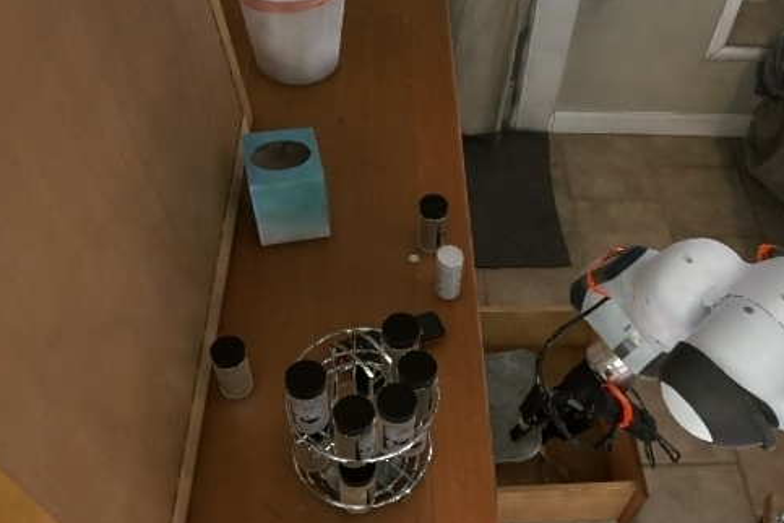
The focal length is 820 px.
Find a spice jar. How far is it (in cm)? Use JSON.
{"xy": [312, 406], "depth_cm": 88.9}
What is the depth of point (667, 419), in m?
2.175
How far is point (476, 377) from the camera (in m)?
1.174
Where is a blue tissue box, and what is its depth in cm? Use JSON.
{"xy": [275, 158], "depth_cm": 129.8}
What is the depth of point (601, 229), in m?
2.572
